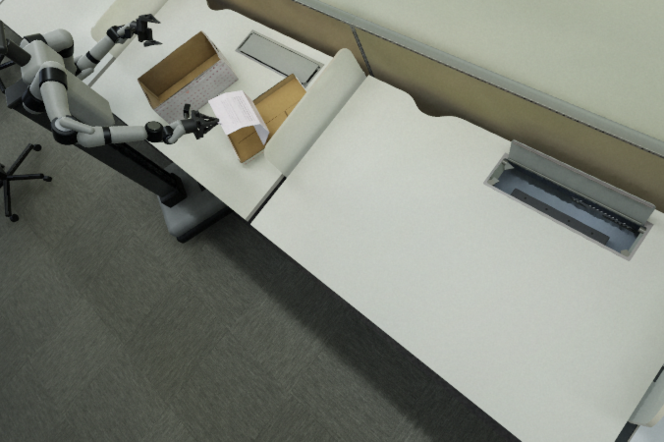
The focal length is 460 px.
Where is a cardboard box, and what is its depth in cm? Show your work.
Position in the image: (198, 68)
Edge pixels: (150, 107), (221, 53)
Size in the image = √((221 − 150)² + (107 − 53)²) = 89 px
Real size ≈ 41.2 cm
Depth = focal length × real size ÷ size in the image = 460 × 41.2 ÷ 89 = 212.9 cm
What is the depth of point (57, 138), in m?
1.603
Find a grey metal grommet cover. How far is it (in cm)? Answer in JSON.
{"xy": [285, 58], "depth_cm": 215.2}
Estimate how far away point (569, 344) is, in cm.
135.6
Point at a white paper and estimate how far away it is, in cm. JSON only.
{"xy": [237, 111], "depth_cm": 188.6}
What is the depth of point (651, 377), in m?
1.264
